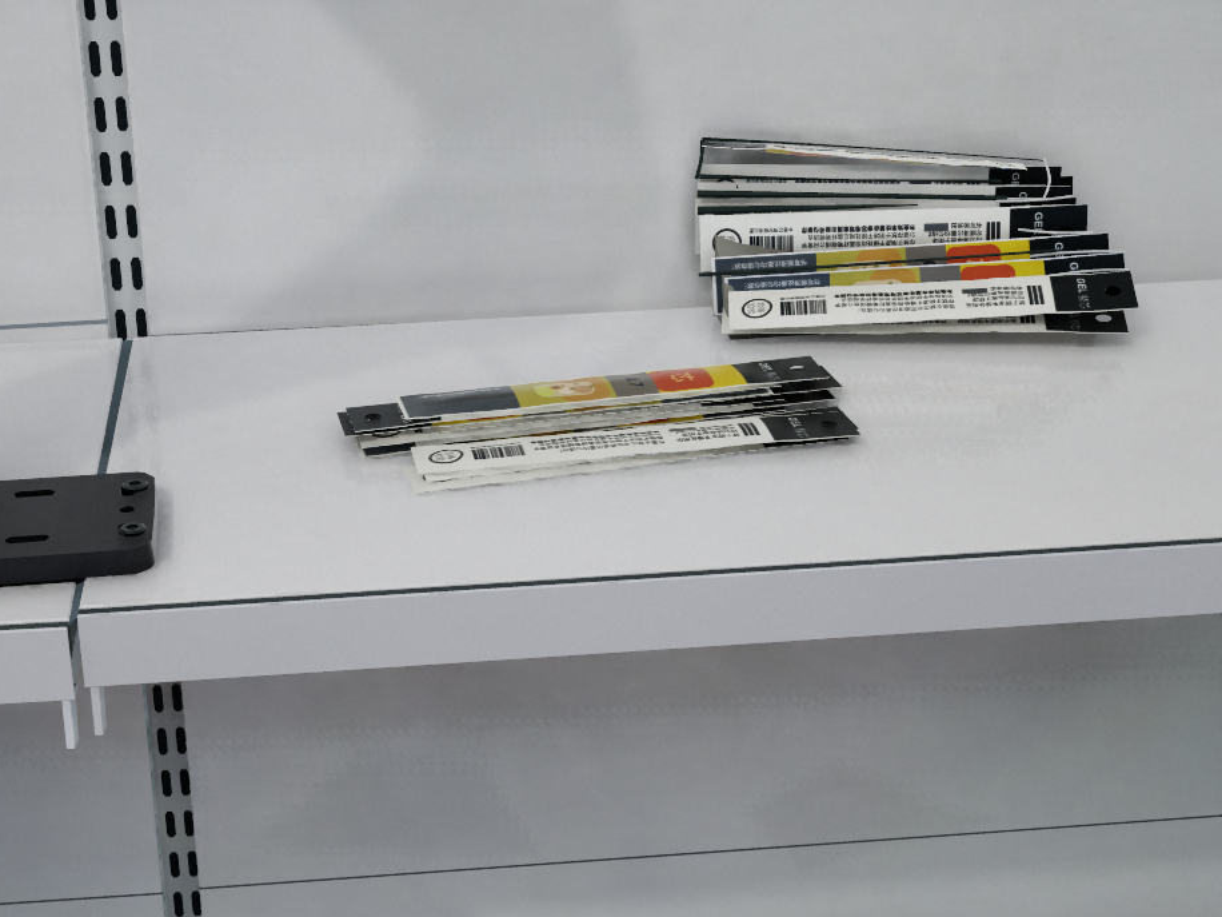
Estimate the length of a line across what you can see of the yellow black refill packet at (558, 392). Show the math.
Actual size ≈ 17.7 cm
Endpoints: (400, 408), (820, 366)
Apparent size = √((820 - 400)² + (408 - 366)²) = 422 px
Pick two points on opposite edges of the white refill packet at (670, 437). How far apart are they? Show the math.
Actual size ≈ 17.6 cm
Endpoints: (415, 460), (850, 422)
Apparent size = √((850 - 415)² + (460 - 422)²) = 437 px
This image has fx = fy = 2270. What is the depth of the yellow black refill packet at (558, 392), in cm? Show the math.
Depth = focal length · actual size / apparent size = 2270 · 17.7 / 422 = 95.2 cm
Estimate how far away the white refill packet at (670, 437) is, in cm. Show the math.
Depth = focal length · actual size / apparent size = 2270 · 17.6 / 437 = 91.4 cm
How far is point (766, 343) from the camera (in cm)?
101.3
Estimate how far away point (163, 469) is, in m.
0.899
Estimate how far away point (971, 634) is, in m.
1.157
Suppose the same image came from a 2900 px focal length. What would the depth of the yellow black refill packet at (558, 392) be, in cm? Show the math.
Depth = focal length · actual size / apparent size = 2900 · 17.7 / 422 = 121.6 cm
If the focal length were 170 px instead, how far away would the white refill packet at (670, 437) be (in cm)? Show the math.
Depth = focal length · actual size / apparent size = 170 · 17.6 / 437 = 6.8 cm
